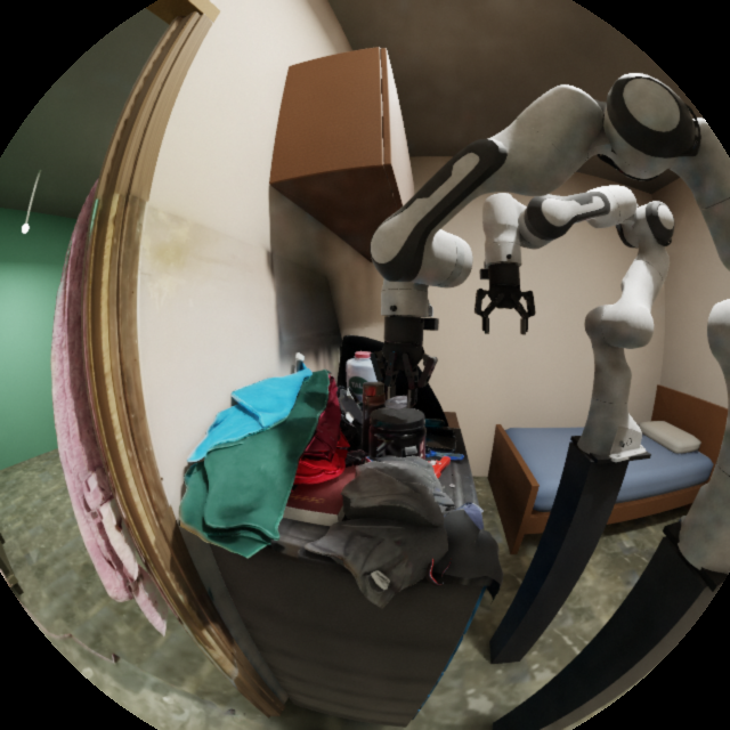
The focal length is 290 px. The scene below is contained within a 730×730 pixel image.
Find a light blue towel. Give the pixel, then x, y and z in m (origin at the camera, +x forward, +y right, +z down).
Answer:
[232, 426], at (0.464, -0.234, 0.107)

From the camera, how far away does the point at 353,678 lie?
0.392 m

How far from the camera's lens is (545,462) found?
160.0 cm

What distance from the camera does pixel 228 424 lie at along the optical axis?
0.466 m

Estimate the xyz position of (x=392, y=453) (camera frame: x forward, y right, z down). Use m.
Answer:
(0.554, 0.055, 0.175)

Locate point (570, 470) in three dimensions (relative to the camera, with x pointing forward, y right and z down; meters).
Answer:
(0.635, 0.582, 0.298)

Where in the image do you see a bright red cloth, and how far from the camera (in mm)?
[313, 472], 464 mm

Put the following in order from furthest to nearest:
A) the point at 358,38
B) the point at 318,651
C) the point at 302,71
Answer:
the point at 358,38 → the point at 302,71 → the point at 318,651

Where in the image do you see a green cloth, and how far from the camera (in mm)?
[251, 493], 380 mm

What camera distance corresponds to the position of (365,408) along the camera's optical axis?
0.669m

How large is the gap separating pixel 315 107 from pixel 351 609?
1.046 m

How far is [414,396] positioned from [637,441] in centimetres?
65.3

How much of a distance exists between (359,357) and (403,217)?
0.463 meters

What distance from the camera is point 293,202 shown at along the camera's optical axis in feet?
2.263

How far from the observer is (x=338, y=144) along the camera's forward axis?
1.700 feet

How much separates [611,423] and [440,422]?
476 mm

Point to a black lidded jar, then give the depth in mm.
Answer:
(379,448), 568 mm

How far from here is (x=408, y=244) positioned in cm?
35.4

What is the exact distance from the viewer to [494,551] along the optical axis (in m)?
0.324

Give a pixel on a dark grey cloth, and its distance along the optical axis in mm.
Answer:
(388, 549), 324 mm

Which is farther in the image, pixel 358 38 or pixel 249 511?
pixel 358 38

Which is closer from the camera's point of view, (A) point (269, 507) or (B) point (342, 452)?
(A) point (269, 507)
